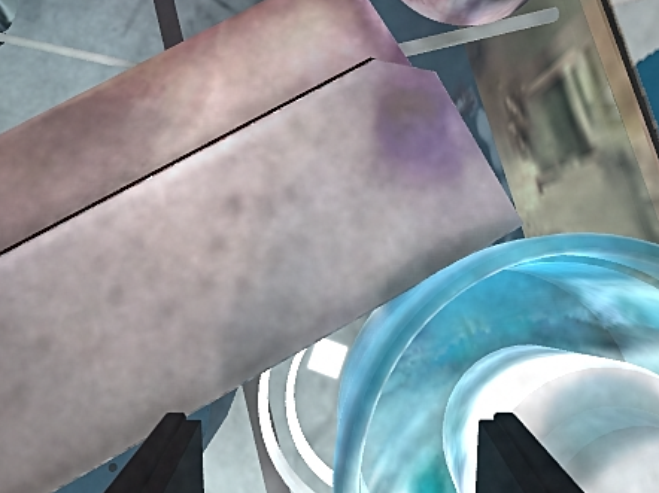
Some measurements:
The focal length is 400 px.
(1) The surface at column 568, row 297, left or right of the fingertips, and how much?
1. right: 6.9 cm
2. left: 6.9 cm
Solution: 1
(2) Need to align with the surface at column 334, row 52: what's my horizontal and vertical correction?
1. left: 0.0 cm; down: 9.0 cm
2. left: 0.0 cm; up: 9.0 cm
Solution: 2
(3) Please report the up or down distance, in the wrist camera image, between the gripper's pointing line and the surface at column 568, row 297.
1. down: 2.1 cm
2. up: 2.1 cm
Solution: 2
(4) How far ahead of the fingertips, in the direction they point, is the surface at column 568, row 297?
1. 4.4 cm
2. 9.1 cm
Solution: 1
